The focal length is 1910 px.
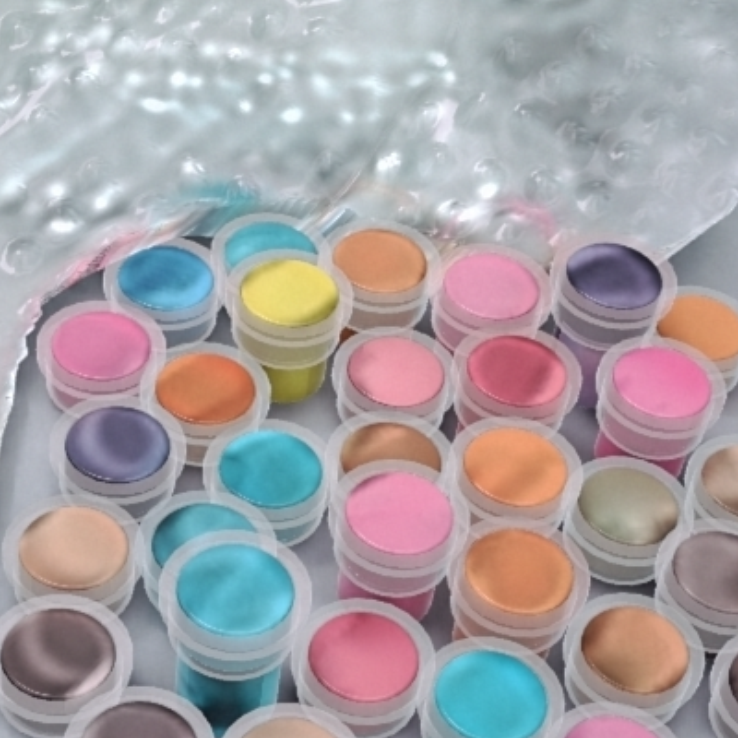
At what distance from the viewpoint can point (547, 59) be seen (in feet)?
1.351

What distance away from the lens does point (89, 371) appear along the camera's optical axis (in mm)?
370

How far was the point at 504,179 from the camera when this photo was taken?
408mm

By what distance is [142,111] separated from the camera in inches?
15.75

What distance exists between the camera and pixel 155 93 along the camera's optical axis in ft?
1.308

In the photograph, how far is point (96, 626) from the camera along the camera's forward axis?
327 millimetres

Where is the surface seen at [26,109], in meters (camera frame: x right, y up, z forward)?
(-0.070, 0.053, 0.391)

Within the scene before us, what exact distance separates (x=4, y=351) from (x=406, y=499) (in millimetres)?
91

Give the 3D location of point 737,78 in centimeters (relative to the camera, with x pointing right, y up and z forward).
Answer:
(8.1, 6.4, 42.5)

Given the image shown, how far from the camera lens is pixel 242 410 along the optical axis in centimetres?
36.6

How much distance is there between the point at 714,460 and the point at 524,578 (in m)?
0.059

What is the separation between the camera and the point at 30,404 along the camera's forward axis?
37.9cm

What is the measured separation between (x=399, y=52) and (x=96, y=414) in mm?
107

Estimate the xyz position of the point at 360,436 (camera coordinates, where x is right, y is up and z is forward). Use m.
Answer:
(-0.002, -0.013, 0.366)

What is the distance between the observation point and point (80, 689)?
31.8cm

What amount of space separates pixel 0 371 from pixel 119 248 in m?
0.043

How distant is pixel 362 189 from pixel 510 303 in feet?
0.166

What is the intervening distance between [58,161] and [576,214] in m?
0.109
